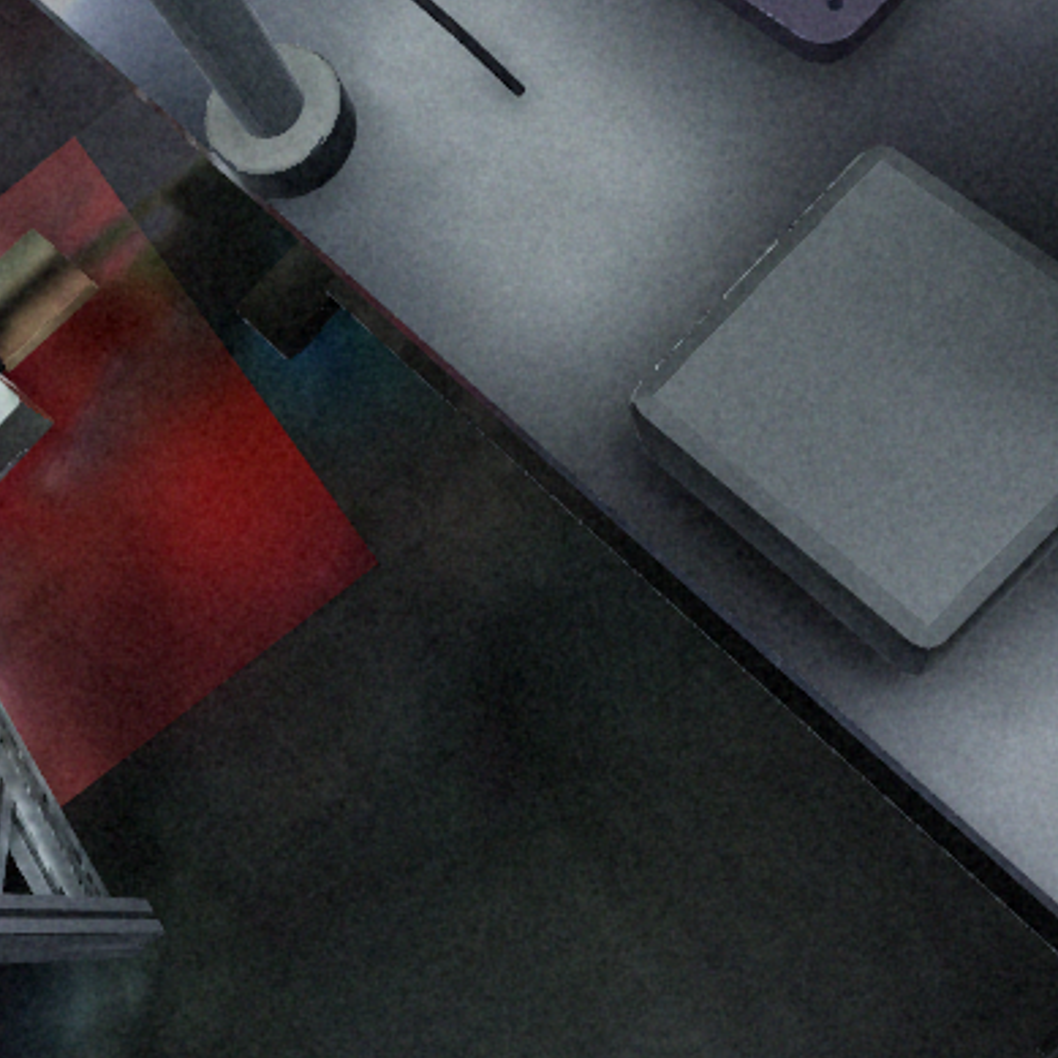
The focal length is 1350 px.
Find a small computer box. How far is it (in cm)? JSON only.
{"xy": [966, 360], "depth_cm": 37.0}
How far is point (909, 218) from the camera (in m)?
0.383
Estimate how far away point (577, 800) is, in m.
1.185
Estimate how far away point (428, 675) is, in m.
1.243
